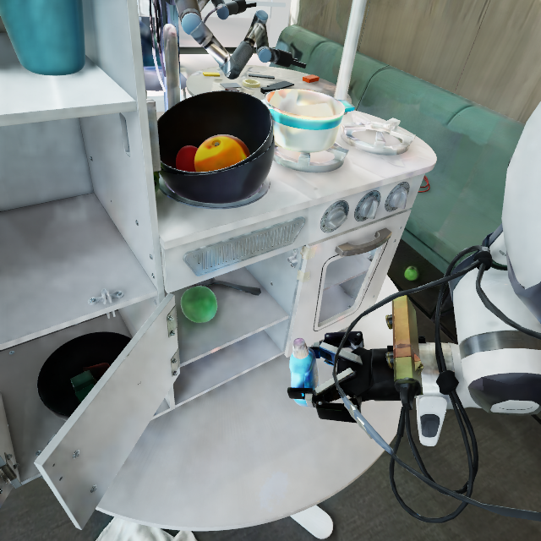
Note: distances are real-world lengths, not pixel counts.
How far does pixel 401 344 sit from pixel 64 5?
48.8cm

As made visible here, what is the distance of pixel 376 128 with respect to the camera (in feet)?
2.651

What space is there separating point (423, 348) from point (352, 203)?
0.249 meters

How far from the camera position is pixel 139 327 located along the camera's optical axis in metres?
0.728

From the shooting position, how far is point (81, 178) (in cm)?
66.0

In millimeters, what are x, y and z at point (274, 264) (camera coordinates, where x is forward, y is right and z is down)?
(750, 7, -12)

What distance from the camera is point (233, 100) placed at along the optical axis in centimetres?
59.4

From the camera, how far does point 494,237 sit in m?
0.409

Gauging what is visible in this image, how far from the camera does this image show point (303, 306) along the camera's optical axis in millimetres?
748

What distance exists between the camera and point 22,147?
58.4 centimetres

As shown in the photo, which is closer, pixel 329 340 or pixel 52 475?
pixel 52 475

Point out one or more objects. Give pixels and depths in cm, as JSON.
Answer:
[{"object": "black bowl", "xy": [218, 187], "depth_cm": 51.2}, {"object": "black utensil", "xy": [207, 282], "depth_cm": 80.1}, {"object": "white pot", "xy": [299, 130], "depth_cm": 59.8}]

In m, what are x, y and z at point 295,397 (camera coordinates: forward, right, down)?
(0.581, 0.036, 0.184)

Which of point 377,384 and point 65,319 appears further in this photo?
point 377,384

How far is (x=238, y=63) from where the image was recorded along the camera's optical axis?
184.7cm

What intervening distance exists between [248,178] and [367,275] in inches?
16.23

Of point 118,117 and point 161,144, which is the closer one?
point 118,117

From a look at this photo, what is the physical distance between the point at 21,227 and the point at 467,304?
61.9 cm
